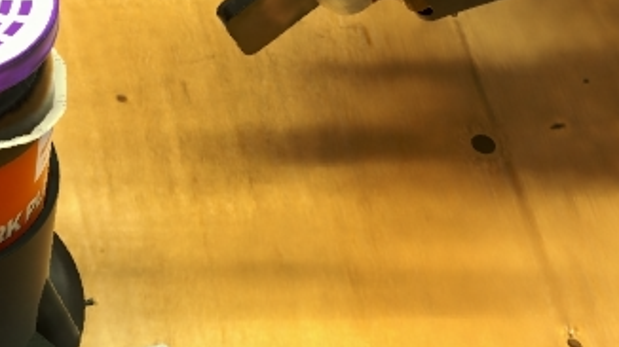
**Question:** What distance is pixel [477, 78] from the camera at in centimetres? A rough figure will do.
**Answer:** 66 cm.

**Question:** Distance from camera to pixel [285, 232]: does it exceed 130 cm? Return a boolean.
**Answer:** False

**Question:** How far away from the viewer does pixel [164, 334] sit in centimetres? A rough figure will do.
**Answer:** 55 cm.

**Question:** If you measured from the camera, would pixel [46, 71] or pixel [78, 90] be closer?
**Answer:** Pixel [46, 71].

